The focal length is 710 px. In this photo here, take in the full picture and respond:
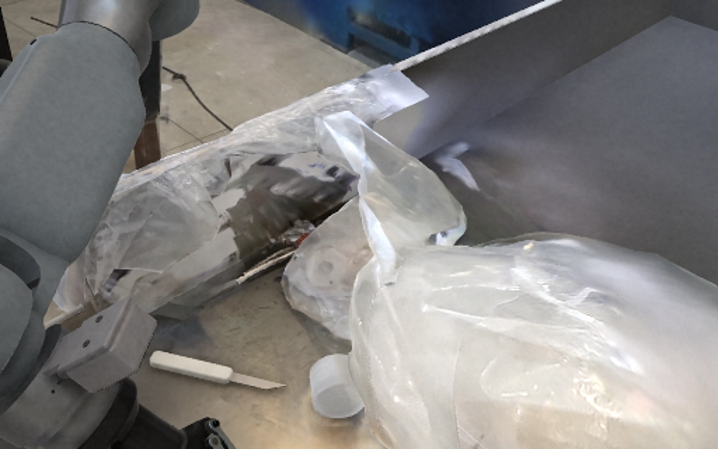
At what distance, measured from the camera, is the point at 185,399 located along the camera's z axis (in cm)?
73.3

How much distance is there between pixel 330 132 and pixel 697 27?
1.296m

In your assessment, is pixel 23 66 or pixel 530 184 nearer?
pixel 23 66

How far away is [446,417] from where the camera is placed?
59.0 cm

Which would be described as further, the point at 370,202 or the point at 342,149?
the point at 342,149

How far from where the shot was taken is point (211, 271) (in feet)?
2.870

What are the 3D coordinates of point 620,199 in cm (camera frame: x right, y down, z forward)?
(39.9, -3.7, 109.1)

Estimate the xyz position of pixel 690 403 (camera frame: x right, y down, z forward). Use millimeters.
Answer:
(261, 141, 563)

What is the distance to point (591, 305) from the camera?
0.624 m

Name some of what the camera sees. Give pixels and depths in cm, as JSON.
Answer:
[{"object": "white handled knife", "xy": [225, 373], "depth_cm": 75.0}, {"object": "white cap", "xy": [335, 393], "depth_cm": 70.1}]

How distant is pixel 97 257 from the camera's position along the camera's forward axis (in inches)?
28.56

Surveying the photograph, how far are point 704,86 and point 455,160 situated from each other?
64.8 cm

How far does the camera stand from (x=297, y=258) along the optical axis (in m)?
0.876

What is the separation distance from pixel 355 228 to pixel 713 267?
499mm

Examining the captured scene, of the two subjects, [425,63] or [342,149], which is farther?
[425,63]

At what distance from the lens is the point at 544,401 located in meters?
0.543

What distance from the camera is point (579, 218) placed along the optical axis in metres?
1.044

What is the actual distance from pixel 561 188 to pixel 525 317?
0.565 meters
